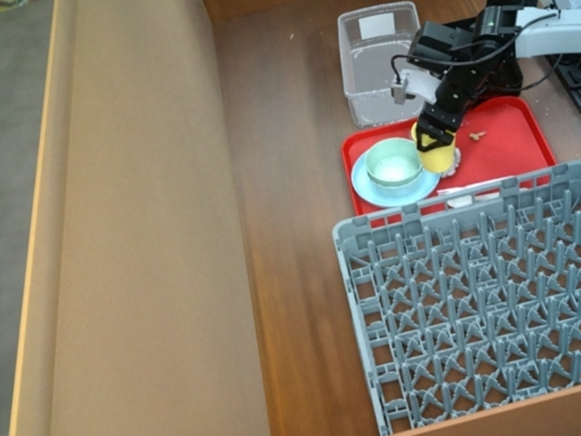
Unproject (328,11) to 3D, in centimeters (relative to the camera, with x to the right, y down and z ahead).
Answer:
(10.2, -54.8, 209.6)

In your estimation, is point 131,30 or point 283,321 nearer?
point 131,30

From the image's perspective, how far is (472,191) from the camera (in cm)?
145.8

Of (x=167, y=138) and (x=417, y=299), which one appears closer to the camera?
(x=167, y=138)

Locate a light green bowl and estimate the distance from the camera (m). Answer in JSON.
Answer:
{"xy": [382, 160], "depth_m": 1.652}

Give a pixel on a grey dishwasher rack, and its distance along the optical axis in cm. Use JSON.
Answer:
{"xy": [468, 216], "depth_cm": 150.0}

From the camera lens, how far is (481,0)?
198.2 centimetres

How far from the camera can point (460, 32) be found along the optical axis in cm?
121.8

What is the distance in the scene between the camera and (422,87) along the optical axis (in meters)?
1.304

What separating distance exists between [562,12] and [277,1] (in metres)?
1.143

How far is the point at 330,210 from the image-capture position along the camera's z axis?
1643 mm

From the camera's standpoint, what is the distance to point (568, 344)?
1.330m

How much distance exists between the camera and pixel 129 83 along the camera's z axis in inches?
41.29

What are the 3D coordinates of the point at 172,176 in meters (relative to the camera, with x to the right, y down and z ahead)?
(-0.172, -0.061, 1.148)

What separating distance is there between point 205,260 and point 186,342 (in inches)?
10.11

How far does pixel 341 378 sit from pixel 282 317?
0.179 m

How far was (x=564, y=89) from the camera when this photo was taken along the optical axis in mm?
1717

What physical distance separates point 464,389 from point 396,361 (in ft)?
0.423

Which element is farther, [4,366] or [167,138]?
[4,366]
